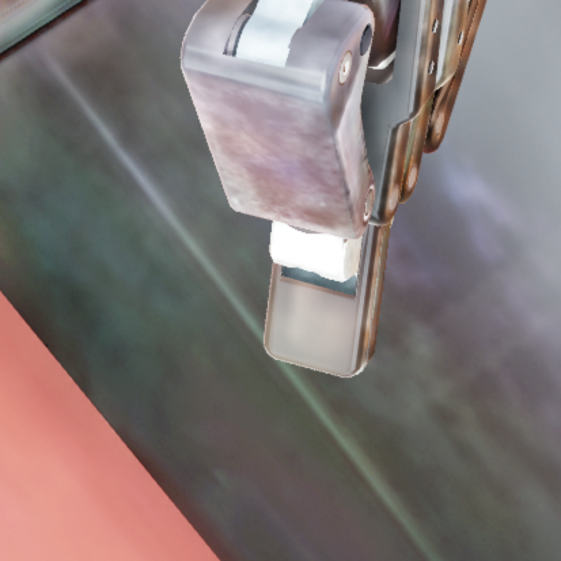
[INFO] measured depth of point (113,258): 78.5 centimeters.
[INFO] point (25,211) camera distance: 78.3 centimeters.
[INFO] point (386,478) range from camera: 80.9 centimeters.
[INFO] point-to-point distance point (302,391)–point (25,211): 13.1 centimeters.
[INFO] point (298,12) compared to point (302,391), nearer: Point (298,12).
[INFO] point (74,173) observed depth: 76.9 centimeters.
